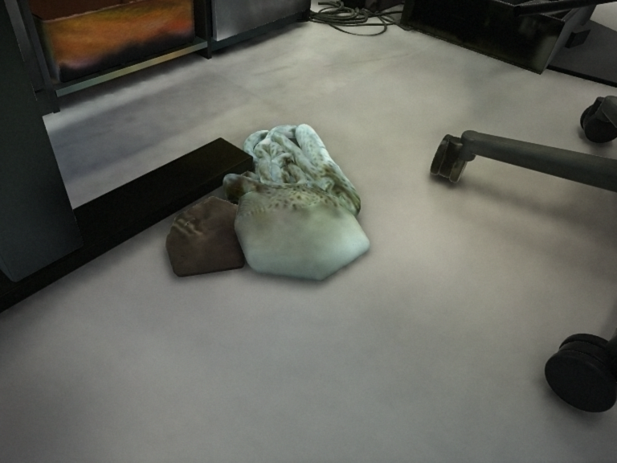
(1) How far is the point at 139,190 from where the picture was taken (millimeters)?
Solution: 602 millimetres
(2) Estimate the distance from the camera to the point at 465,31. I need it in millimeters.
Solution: 1142 millimetres
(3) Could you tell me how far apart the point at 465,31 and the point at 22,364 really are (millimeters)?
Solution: 1146 millimetres
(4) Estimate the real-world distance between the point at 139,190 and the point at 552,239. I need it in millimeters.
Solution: 581 millimetres
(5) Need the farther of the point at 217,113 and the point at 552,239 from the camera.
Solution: the point at 217,113
